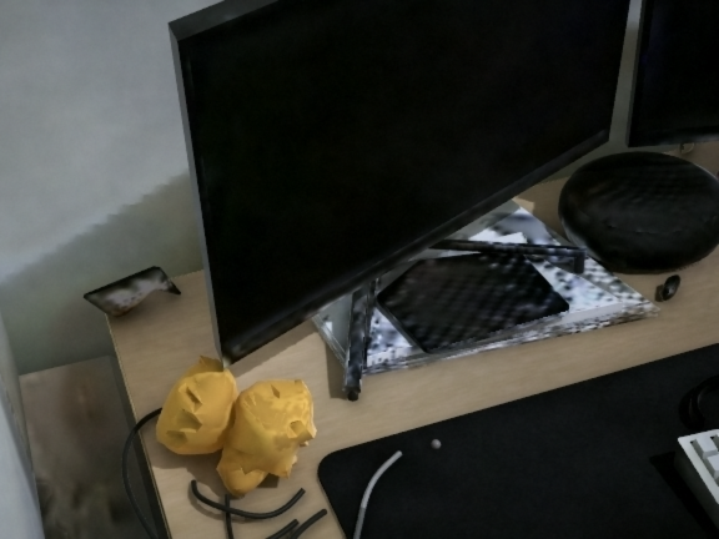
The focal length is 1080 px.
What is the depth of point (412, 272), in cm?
115.6
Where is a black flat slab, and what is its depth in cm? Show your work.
Position in the image: (504, 298)
Opposite edges: (392, 317), (541, 274)
Size in pixels = sqrt((541 - 392)^2 + (317 - 274)^2) = 155 px
Actual size: about 16.8 cm
Depth = focal length * actual size / size in pixels = 1080 * 16.8 / 155 = 117.1 cm
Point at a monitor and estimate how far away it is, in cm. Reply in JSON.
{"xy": [316, 213], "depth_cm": 94.2}
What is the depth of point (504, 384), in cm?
105.5
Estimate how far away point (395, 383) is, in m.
1.073
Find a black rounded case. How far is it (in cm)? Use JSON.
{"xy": [604, 207], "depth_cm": 116.3}
